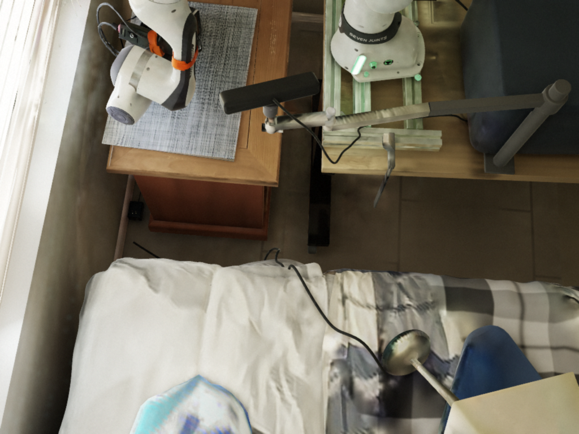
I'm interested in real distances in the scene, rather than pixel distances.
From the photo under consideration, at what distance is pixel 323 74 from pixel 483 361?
2.522 ft

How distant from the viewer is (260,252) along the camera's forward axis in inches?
87.62

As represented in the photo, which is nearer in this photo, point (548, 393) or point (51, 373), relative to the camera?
point (548, 393)

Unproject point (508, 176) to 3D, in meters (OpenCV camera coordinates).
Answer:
(0.514, -0.095, 1.573)

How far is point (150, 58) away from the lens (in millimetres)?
1451

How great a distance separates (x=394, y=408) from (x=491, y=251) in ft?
3.213

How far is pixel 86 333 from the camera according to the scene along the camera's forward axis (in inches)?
58.51

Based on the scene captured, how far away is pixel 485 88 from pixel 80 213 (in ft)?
3.433

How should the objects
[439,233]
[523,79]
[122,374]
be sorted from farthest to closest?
[439,233], [122,374], [523,79]

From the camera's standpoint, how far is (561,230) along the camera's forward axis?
2.297m

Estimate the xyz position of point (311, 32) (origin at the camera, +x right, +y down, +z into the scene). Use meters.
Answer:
(0.082, -0.691, 2.510)

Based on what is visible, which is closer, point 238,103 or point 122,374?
point 238,103

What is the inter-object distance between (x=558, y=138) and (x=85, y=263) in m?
1.240

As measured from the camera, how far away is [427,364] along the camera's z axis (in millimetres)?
1473

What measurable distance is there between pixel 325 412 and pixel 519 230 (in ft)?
3.833

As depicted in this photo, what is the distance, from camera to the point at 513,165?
61.67 inches

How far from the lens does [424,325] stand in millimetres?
1505

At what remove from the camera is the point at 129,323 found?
1492mm

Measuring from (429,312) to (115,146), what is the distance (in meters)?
0.855

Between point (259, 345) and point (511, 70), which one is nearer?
point (511, 70)

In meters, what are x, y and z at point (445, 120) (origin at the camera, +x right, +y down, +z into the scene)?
(0.374, -0.233, 1.609)

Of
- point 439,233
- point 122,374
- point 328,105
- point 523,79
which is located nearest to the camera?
point 523,79

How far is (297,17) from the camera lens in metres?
2.487
